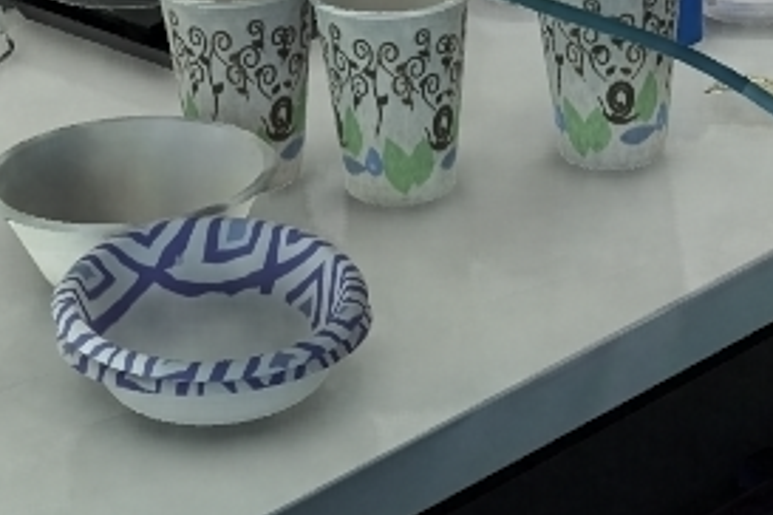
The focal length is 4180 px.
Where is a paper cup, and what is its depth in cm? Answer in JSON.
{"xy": [386, 55], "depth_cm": 218.0}
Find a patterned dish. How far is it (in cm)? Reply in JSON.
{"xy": [162, 406], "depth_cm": 196.6}
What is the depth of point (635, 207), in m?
2.22
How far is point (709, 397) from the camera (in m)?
2.15
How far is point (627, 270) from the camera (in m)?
2.14
